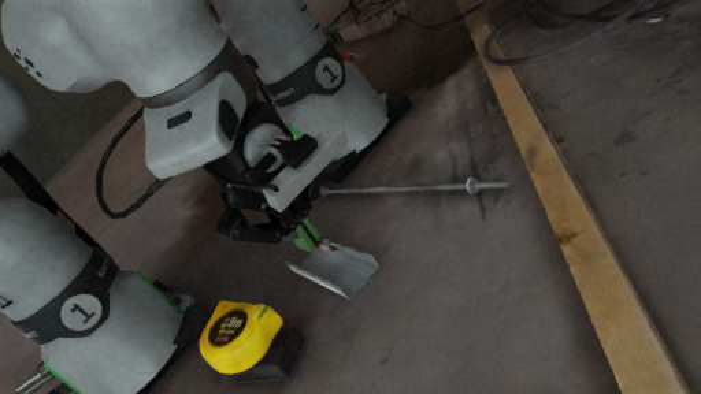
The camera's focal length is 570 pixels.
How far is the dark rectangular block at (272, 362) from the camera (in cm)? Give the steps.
True size ≈ 6.6 cm
Endpoints: (252, 381), (303, 336)
Size in the image = sqrt((303 - 252)^2 + (381 - 336)^2) = 68 px
Distance from the camera = focal length * true size / size in the image = 570 * 6.6 / 68 = 55.3 cm
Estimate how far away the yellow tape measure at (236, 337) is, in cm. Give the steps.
True size ≈ 6.8 cm
Endpoints: (217, 370), (255, 305)
Size in the image = sqrt((255 - 217)^2 + (370 - 305)^2) = 75 px
Distance from the camera = focal length * true size / size in the image = 570 * 6.8 / 75 = 51.7 cm
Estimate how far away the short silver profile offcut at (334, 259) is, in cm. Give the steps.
True size ≈ 5.0 cm
Endpoints: (321, 285), (342, 245)
Size in the image = sqrt((342 - 321)^2 + (285 - 245)^2) = 45 px
Distance from the camera = focal length * true size / size in the image = 570 * 5.0 / 45 = 63.3 cm
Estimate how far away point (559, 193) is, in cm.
47.6
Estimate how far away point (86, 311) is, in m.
0.61
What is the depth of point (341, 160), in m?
0.79
